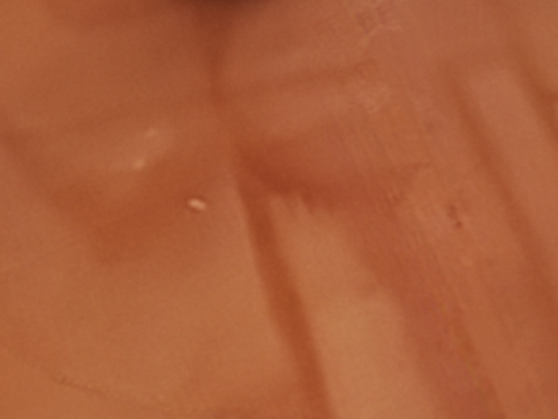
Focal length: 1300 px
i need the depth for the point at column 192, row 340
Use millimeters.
235
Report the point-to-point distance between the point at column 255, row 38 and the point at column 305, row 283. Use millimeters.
77
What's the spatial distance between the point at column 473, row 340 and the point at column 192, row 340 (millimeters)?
50
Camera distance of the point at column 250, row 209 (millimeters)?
257
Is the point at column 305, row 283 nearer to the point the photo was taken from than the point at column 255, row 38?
Yes.
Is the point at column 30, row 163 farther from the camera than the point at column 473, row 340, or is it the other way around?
point at column 30, row 163
